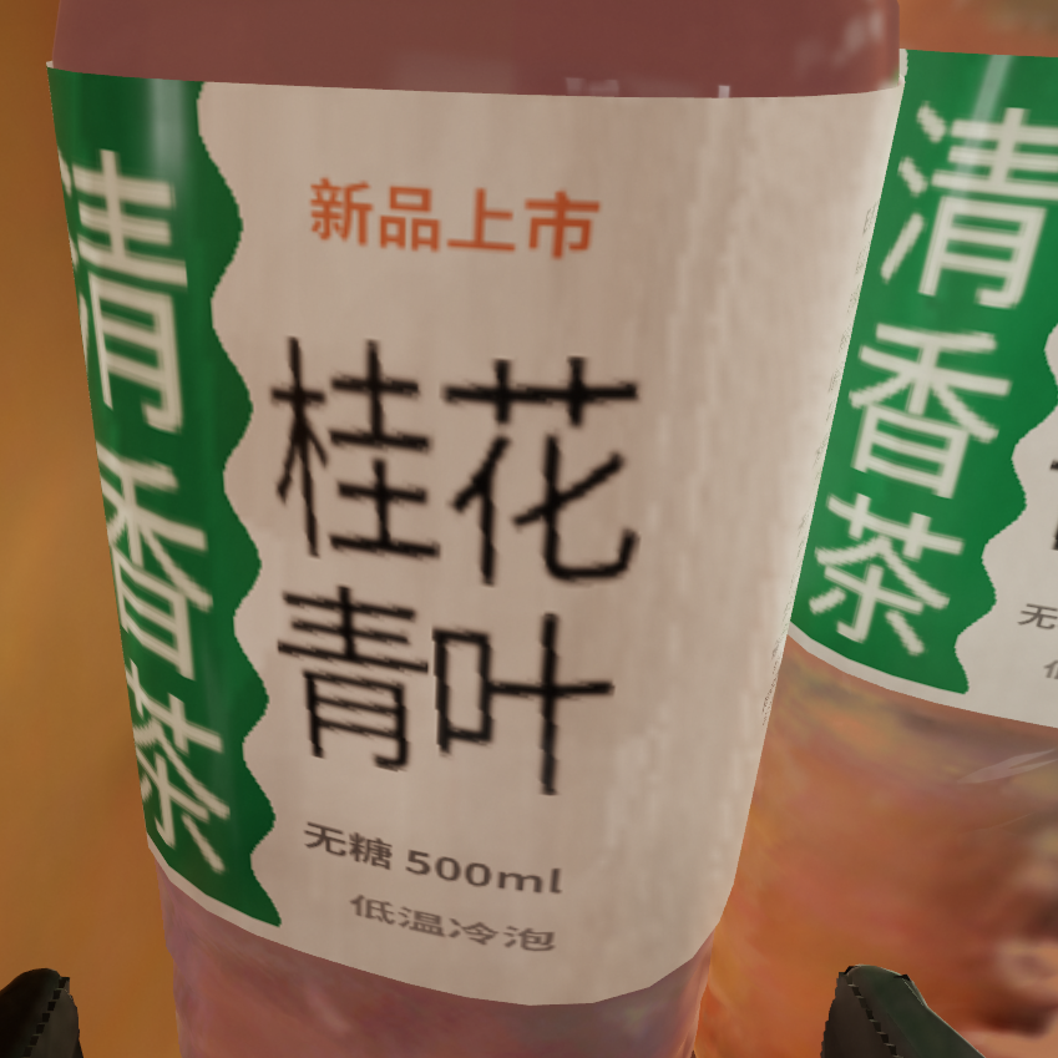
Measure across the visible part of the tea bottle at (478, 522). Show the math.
Physical span ≈ 5.1 cm
Edges: (105, 522), (810, 522)
Span in pixels = 810 − 105 = 705 px
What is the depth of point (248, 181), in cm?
6.0
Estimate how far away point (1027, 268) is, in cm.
9.9
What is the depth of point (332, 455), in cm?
6.6
